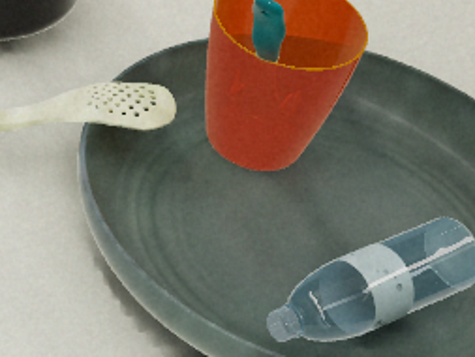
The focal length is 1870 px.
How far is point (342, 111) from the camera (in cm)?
100.3
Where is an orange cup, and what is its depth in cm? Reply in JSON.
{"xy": [256, 93], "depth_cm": 91.1}
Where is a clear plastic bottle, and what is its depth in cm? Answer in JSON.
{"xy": [342, 303], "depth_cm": 84.2}
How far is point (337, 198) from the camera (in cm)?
94.8
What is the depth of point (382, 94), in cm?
100.3
